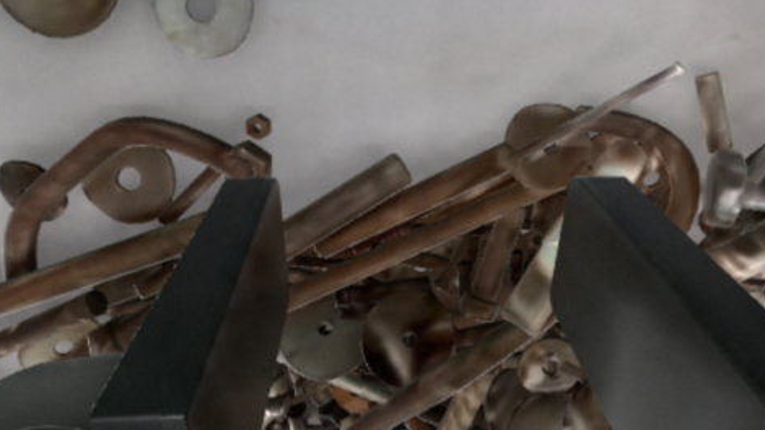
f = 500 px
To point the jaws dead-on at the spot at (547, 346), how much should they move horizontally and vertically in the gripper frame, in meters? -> 0.049 to the right and 0.079 down
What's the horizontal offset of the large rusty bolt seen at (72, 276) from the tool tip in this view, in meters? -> 0.090 to the left
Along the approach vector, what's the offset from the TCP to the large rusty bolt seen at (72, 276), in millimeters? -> 52
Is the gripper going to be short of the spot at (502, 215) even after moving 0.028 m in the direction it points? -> yep
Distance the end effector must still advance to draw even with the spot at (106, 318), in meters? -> 0.065
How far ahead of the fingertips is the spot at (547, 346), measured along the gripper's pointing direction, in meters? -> 0.057
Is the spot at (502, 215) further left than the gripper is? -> nope
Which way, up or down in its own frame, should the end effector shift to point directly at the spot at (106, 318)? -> down
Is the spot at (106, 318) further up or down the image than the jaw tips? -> down
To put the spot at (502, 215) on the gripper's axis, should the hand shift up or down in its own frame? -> down
